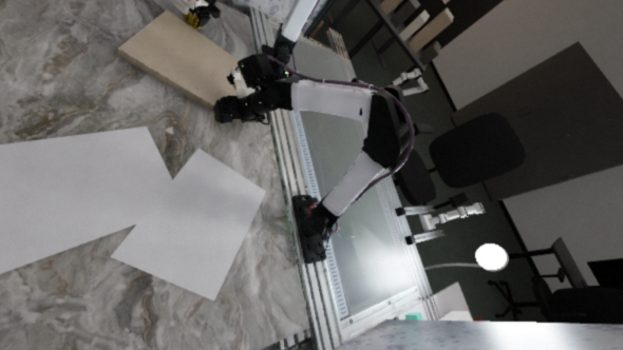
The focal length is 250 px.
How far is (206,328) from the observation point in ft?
1.607

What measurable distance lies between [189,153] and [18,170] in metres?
0.279

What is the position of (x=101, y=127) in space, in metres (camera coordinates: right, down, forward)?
(-0.441, -0.101, 0.522)

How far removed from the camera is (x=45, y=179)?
0.435 m

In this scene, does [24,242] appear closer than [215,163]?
Yes

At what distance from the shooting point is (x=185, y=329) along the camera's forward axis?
469mm

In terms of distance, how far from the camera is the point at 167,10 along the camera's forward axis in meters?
0.753

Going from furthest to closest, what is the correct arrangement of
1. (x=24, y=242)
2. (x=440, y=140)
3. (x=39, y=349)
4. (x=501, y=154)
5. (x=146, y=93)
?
(x=440, y=140) > (x=501, y=154) > (x=146, y=93) > (x=24, y=242) > (x=39, y=349)

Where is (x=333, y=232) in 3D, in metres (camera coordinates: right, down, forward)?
(0.068, 0.180, 0.774)

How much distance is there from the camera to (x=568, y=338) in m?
0.424

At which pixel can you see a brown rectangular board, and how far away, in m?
(171,49), 0.680 m

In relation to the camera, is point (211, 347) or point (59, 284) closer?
point (59, 284)

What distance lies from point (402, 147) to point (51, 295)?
2.034 ft

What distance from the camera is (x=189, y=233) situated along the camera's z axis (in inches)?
21.24

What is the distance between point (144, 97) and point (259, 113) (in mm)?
280

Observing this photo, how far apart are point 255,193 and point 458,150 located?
184.8cm

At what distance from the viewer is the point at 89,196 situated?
461 mm

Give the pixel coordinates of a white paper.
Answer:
(205, 215)

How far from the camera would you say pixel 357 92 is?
44.8 cm
